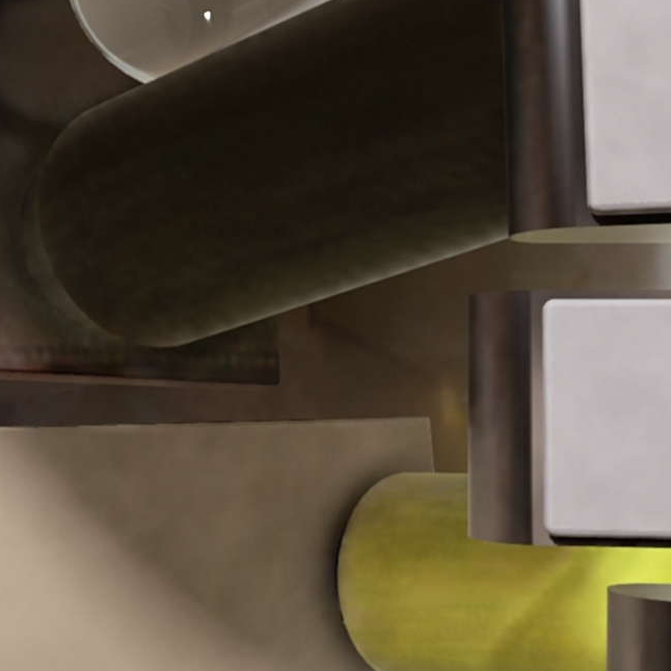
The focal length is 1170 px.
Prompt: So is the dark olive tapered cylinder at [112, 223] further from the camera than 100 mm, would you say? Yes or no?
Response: yes

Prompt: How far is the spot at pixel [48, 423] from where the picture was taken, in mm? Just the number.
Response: 597

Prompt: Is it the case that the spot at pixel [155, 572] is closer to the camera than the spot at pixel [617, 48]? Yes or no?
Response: no

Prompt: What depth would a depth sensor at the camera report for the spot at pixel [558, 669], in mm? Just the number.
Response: 265

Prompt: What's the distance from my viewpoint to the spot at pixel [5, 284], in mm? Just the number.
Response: 318

